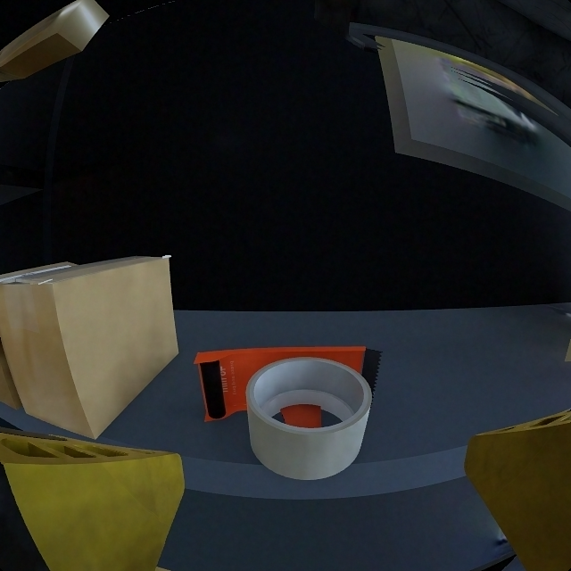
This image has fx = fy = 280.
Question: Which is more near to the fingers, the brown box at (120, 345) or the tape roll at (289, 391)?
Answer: the tape roll

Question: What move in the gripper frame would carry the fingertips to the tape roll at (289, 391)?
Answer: left 12mm, then down 12mm, then forward 154mm

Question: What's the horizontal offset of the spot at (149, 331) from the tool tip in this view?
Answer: left 164mm

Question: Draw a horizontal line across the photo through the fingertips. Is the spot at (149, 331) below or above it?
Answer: above

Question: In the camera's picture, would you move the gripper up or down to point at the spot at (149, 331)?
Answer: up

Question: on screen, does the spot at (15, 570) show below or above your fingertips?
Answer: below

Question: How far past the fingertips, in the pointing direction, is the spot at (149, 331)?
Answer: around 204mm

